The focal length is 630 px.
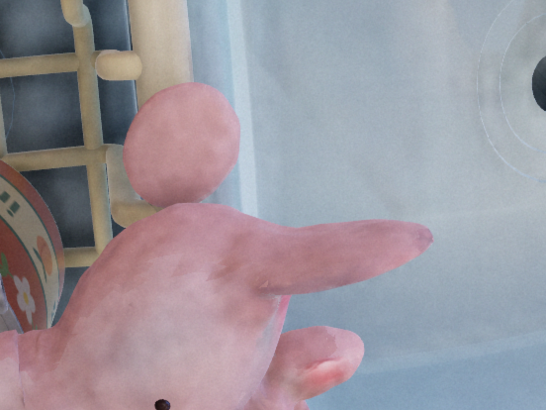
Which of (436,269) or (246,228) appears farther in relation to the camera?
(436,269)

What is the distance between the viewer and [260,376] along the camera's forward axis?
65mm

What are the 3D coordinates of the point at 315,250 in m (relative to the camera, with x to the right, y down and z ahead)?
(0.004, 0.004, 0.057)

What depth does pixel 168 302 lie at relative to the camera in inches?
2.26

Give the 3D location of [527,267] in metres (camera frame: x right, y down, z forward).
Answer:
(0.082, 0.020, 0.190)

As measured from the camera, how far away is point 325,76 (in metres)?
0.16

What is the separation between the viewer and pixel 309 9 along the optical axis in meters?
0.16

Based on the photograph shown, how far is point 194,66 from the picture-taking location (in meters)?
0.10

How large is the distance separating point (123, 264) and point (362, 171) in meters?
0.12

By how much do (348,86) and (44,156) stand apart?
0.08 m

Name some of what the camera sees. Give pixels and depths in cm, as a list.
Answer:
- pink plush toy (135, 369): 5.7 cm

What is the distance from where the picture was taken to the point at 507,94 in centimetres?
17.4

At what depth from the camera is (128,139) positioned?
71mm

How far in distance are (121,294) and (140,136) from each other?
0.02 m

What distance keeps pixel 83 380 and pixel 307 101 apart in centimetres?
11.6

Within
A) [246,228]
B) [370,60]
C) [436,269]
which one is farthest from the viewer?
[436,269]

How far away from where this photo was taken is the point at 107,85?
5.97 inches
